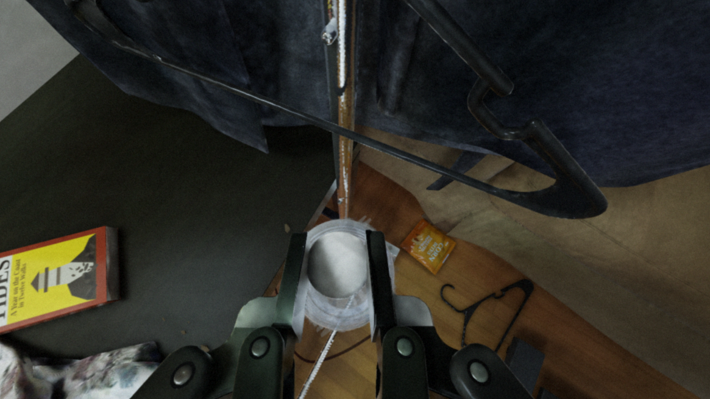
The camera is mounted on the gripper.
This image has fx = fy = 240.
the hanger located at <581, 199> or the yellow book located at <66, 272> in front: The hanger
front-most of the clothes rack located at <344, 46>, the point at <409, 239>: The clothes rack located at <344, 46>
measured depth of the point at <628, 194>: 40 centimeters
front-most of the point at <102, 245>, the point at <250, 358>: The point at <250, 358>
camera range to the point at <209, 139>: 39 centimeters
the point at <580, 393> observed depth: 72 centimeters
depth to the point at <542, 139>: 12 centimeters
